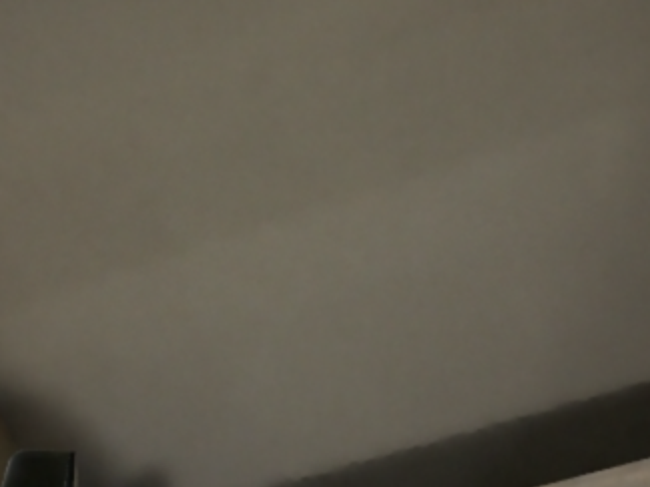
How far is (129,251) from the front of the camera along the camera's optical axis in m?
0.430

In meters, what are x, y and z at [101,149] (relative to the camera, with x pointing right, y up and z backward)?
(-0.063, 0.027, -0.417)

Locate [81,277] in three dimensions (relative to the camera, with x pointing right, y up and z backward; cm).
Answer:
(-7.2, -1.0, -43.4)

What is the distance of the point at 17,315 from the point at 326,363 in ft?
0.307

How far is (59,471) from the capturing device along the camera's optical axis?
0.148 m

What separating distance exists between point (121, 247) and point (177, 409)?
0.182 feet

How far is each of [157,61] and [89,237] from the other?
0.058 metres

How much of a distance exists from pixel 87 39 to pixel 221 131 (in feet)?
0.148

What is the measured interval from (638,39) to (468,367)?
10.7 centimetres

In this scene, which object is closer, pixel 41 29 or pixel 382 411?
pixel 41 29

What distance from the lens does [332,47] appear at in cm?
40.0

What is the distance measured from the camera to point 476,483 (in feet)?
1.481

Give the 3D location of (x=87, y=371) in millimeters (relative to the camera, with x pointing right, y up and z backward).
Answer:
(-72, -39, -447)

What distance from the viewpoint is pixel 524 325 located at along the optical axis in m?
0.429

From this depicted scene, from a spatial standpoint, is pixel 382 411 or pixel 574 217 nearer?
pixel 574 217

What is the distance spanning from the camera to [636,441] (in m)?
0.441

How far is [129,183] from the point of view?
42.1 centimetres

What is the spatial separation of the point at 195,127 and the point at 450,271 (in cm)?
8.3

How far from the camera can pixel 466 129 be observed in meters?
0.406

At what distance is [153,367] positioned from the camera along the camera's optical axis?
44.5cm

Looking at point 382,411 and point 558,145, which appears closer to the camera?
point 558,145
